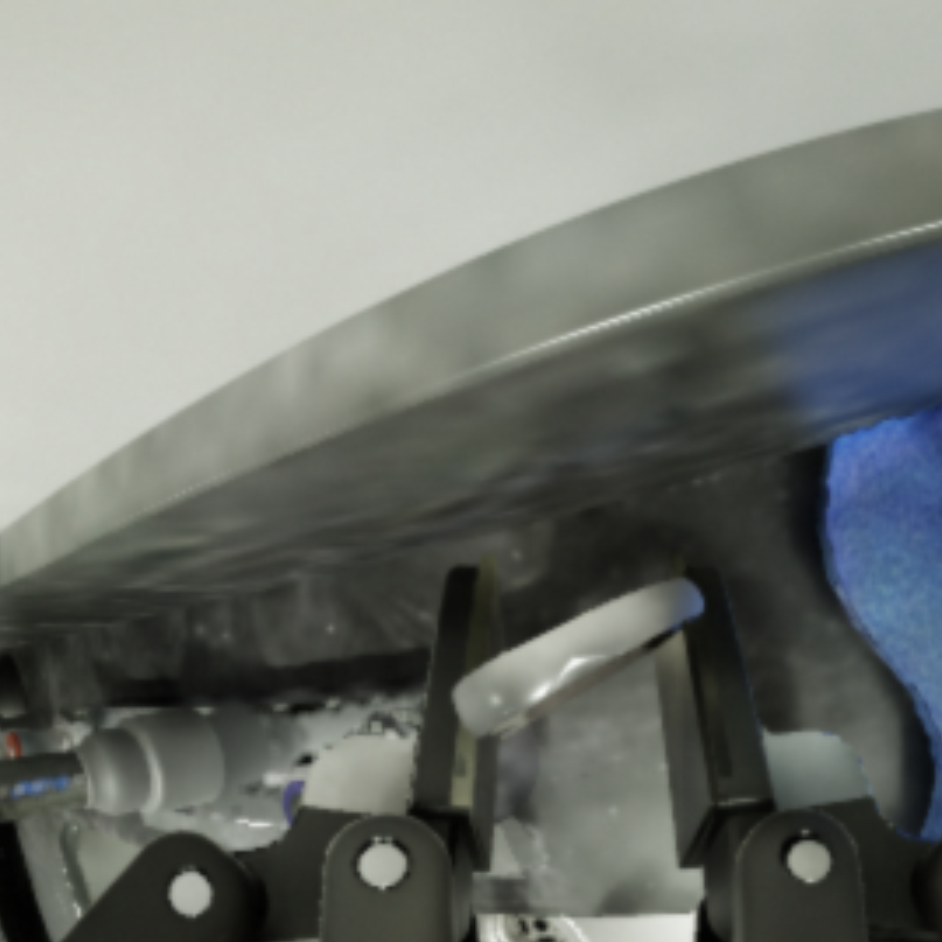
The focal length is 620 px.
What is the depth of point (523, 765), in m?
0.155
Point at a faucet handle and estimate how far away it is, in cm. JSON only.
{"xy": [555, 677], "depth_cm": 5.1}
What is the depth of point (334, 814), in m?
0.055
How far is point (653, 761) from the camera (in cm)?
15.2
